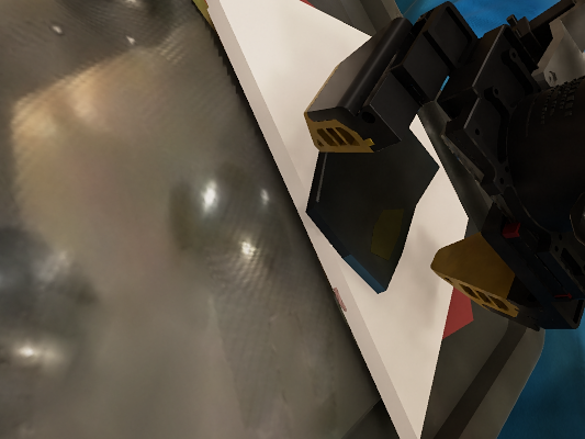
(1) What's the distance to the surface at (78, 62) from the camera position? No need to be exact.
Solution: 0.26 meters
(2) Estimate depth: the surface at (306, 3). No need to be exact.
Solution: 0.40 meters
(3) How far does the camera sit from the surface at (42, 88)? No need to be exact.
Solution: 0.24 meters
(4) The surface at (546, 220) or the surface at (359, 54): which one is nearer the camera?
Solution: the surface at (546, 220)
